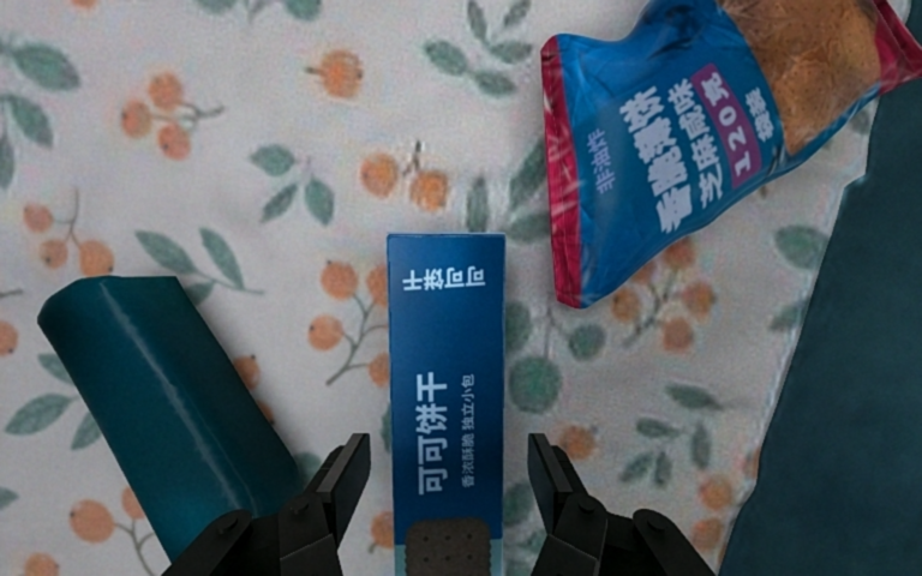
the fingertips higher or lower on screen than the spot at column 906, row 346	lower
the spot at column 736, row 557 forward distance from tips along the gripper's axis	3.3 centimetres
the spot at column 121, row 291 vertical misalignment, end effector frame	7.5 centimetres up
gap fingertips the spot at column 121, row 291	17.3 centimetres
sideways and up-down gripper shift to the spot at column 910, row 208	26.2 centimetres to the right, then 11.9 centimetres up
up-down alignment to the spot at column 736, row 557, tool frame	9.5 centimetres down
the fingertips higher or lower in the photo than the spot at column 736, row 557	higher
